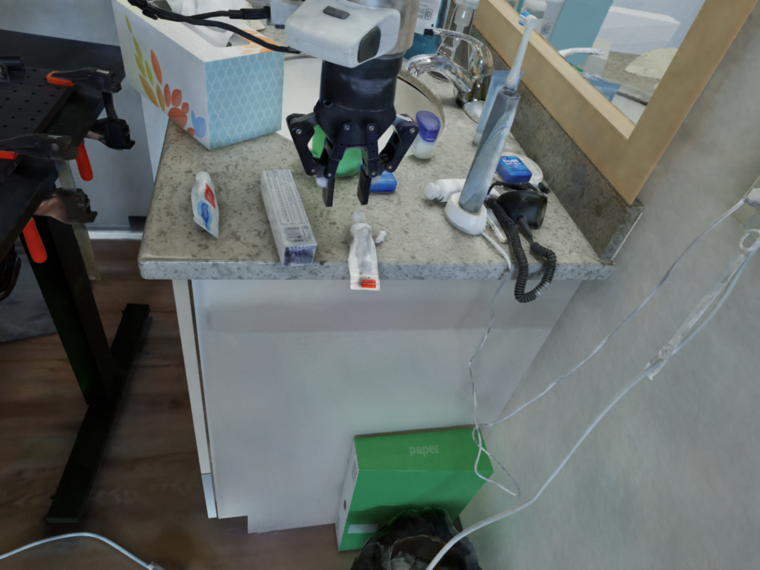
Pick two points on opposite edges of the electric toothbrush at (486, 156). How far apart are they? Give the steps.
Actual size: about 15.2 cm
Endpoints: (467, 211), (511, 90)
Apparent size = sqrt((511 - 467)^2 + (211 - 90)^2) = 129 px
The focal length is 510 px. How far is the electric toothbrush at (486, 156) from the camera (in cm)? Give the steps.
Depth = focal length * actual size / apparent size = 510 * 15.2 / 129 = 60.1 cm
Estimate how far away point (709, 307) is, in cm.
52.8
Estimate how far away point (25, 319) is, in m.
1.439
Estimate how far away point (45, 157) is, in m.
0.658
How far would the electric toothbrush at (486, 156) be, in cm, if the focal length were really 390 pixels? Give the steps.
Depth = focal length * actual size / apparent size = 390 * 15.2 / 129 = 46.0 cm
